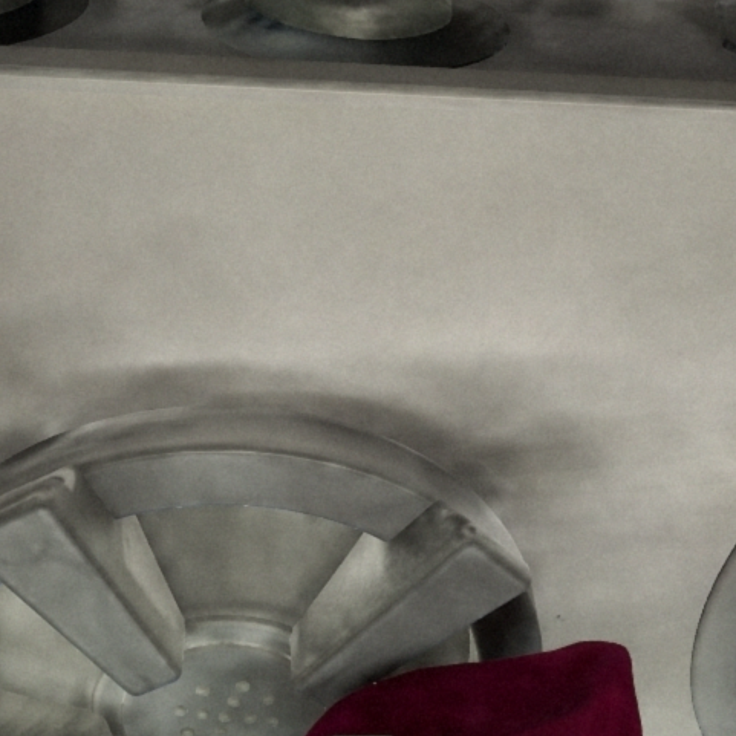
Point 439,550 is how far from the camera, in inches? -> ~7.6 in
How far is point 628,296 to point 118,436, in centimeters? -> ~9.0 cm
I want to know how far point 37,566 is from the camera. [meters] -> ~0.185 m
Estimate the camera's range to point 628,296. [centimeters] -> ~19.5 cm
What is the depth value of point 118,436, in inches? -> ~7.7 in
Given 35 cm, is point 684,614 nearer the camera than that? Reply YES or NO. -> YES
